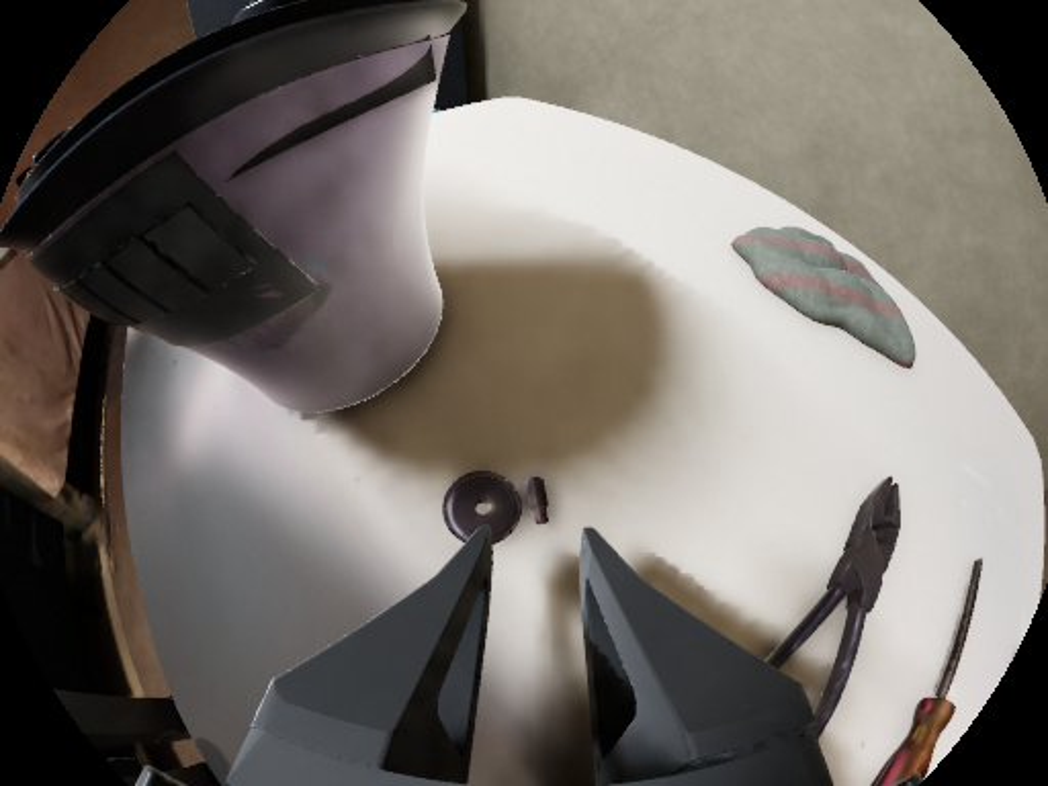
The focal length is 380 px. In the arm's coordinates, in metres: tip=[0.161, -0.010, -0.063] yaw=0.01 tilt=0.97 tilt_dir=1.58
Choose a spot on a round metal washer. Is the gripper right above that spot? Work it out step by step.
Round metal washer: at (453, 514)
Going straight down, the gripper lands at: (534, 560)
Gap right in the picture: about -0.032 m
Gap up in the picture: about 0.016 m
Picture right, in the arm's axes = (cos(yaw), sin(yaw)) = (cos(0.01), sin(0.01)) = (1.000, 0.010)
Picture up, in the arm's axes = (-sin(yaw), cos(yaw)) = (-0.010, 1.000)
Move = gap right * picture right + gap up * picture up = -0.032 * (1.000, 0.010) + 0.016 * (-0.010, 1.000) = (-0.032, 0.016) m
Target = tip + move = (0.161, -0.010) + (-0.032, 0.016) = (0.129, 0.006) m
Length of the move = sqrt((-0.032)^2 + 0.016^2) = 0.036 m
Lined up (within 0.02 m)? 0.036 >= 0.02, so no
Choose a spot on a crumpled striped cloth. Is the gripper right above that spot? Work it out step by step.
Crumpled striped cloth: at (789, 275)
Going straight down, the gripper lands at: (534, 560)
Gap right in the picture: about 0.168 m
Gap up in the picture: about 0.161 m
Picture right, in the arm's axes = (cos(yaw), sin(yaw)) = (cos(0.01), sin(0.01)) = (1.000, 0.010)
Picture up, in the arm's axes = (-sin(yaw), cos(yaw)) = (-0.010, 1.000)
Move = gap right * picture right + gap up * picture up = 0.168 * (1.000, 0.010) + 0.161 * (-0.010, 1.000) = (0.166, 0.163) m
Target = tip + move = (0.161, -0.010) + (0.166, 0.163) = (0.327, 0.153) m
Length of the move = sqrt(0.166^2 + 0.163^2) = 0.233 m
Lined up (within 0.02 m)? 0.233 >= 0.02, so no
